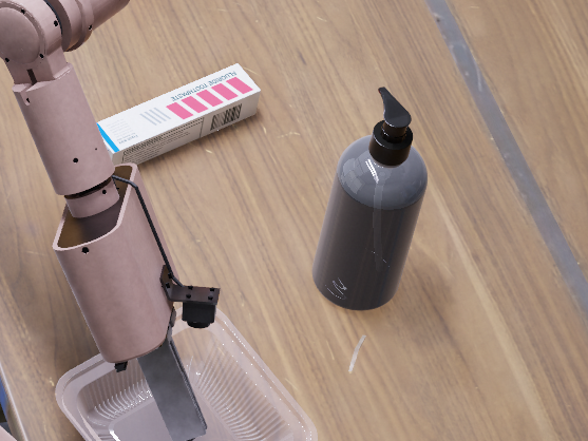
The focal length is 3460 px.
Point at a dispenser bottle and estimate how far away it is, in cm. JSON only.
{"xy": [346, 242], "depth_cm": 263.6}
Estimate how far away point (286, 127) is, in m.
2.80
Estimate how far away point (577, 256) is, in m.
2.76
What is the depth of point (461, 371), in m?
2.68
